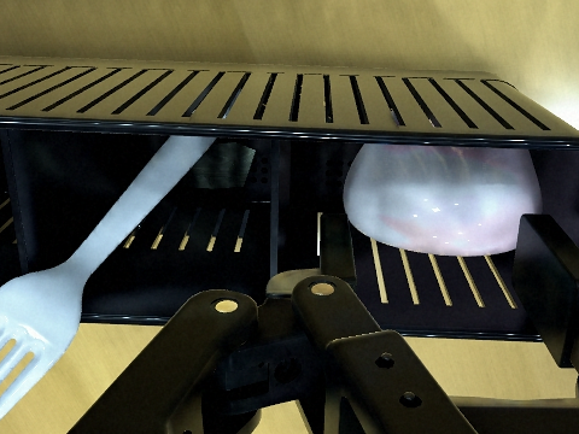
Input: What distance separates pixel (x=431, y=353) from the camera? I need it in millimeters.
Output: 323
Input: From this vantage point, how far off is pixel (x=259, y=376)? I need it in millimeters.
Output: 121
Input: Guess how far the white fork at (x=57, y=303) is from the lens. I need it in millimeters.
Output: 182
Input: Camera distance of pixel (x=345, y=33)? I need it in millimeters.
Output: 261
Input: What's the z-distance of pixel (x=420, y=169) from the camera? I need it in millimeters.
Output: 196
Input: what is distance of pixel (x=229, y=380) to the camera
I need it in millimeters.
Output: 119
